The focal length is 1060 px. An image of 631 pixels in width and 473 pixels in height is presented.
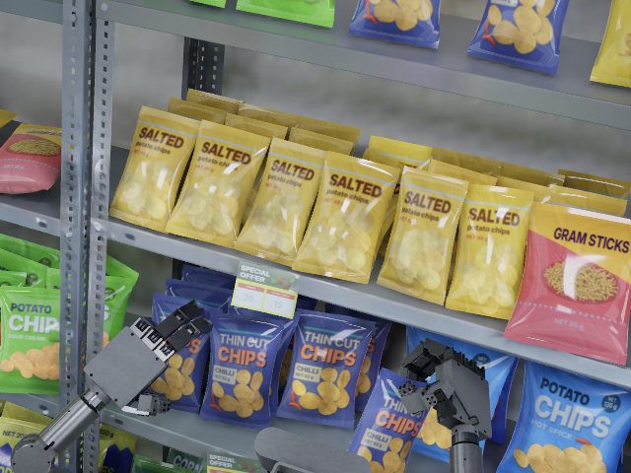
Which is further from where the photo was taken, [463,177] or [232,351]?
[232,351]

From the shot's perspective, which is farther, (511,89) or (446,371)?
(446,371)

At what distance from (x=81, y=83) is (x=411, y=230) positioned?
1.925 feet

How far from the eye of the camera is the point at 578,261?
1539mm

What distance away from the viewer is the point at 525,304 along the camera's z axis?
155.0 centimetres

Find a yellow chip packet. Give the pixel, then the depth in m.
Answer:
(345, 179), 1.672 m

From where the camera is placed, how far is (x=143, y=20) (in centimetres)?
163.7

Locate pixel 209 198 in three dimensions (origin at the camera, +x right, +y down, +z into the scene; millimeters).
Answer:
(-173, -62, 1726)

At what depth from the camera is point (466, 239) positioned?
63.09 inches

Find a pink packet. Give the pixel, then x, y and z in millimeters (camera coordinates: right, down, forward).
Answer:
(591, 273), at (400, 54, 1532)

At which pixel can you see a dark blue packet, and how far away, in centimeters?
[322,374], 193.0 centimeters

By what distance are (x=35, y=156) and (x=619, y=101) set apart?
1.04 metres

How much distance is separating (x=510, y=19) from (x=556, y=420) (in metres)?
0.71

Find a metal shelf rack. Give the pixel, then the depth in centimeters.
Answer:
[96,193], 178.5 centimeters

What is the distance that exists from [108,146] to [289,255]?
1.158ft

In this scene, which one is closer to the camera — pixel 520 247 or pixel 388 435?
pixel 520 247

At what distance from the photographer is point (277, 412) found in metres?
1.96

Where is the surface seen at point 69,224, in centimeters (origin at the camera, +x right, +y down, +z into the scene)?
(-42.4, -2.1, 181.9)

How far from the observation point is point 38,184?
1.86m

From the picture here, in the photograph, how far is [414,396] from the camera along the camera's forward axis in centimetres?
162.0

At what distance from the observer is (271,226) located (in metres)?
1.70
